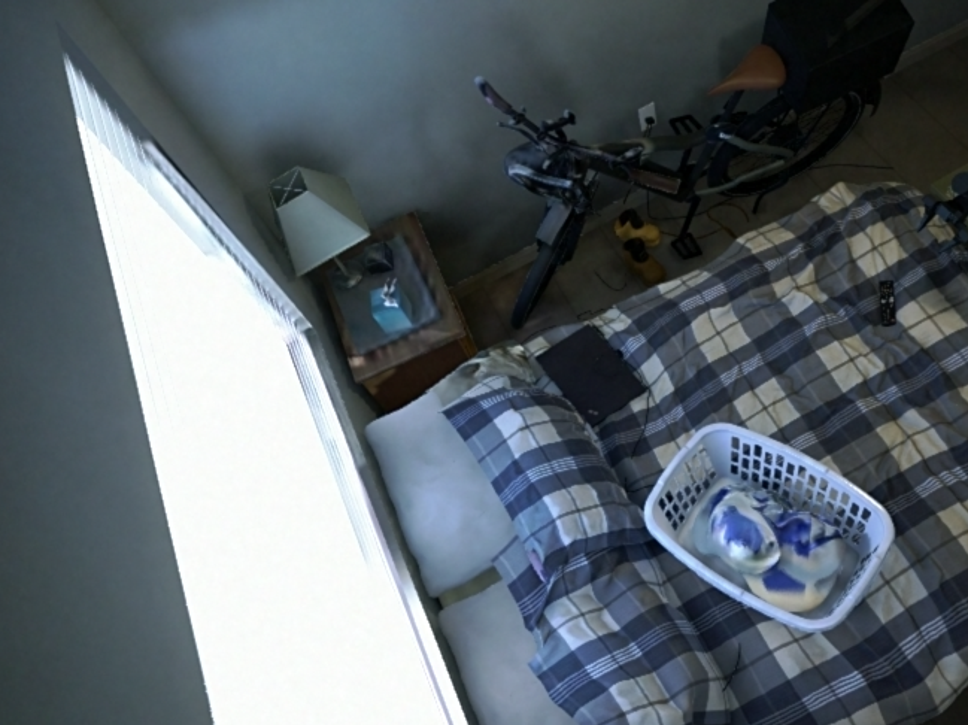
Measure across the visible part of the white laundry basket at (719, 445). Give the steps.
Real size: about 60.1 cm
Opposite edges: (669, 463), (869, 588)
Size in pixels = sqrt((869 - 669)^2 + (588 - 463)^2) = 236 px
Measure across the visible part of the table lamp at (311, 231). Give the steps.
Real size: about 28.9 cm
Opposite edges: (283, 243), (361, 213)
Size in pixels = sqrt((361 - 283)^2 + (243 - 213)^2) = 84 px
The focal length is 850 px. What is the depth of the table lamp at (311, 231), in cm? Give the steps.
Distance = focal length * real size / size in pixels = 850 * 28.9 / 84 = 292.4 cm
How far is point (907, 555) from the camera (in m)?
2.29
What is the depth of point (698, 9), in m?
3.23
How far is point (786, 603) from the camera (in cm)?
227.8
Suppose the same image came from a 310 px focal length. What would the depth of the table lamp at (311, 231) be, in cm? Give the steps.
Distance = focal length * real size / size in pixels = 310 * 28.9 / 84 = 106.7 cm
